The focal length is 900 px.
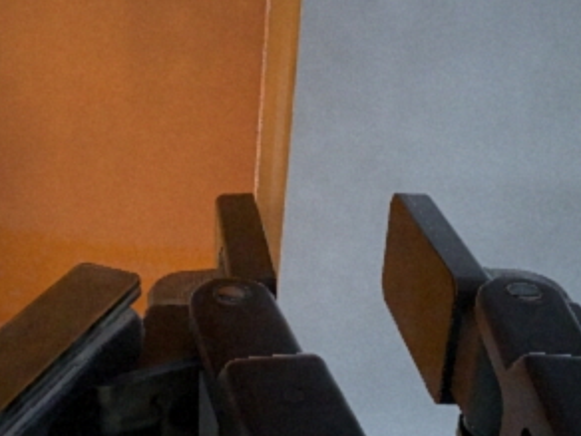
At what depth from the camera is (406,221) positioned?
0.161 m

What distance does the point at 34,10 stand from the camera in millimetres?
291

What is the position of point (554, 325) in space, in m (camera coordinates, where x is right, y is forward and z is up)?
(0.033, 0.122, -0.014)

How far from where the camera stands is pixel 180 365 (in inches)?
4.62

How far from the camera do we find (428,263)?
0.488ft

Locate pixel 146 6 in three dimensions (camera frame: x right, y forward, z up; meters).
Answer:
(-0.047, 0.289, 0.069)

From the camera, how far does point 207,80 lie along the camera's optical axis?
0.299m

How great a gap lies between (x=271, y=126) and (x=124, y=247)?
0.159 meters

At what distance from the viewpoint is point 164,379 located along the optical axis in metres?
0.116

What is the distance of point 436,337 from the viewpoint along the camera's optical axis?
145 mm

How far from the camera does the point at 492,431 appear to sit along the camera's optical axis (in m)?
0.133

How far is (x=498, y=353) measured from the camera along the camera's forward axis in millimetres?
118

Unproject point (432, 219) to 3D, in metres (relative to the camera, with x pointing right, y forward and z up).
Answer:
(0.024, 0.157, 0.000)
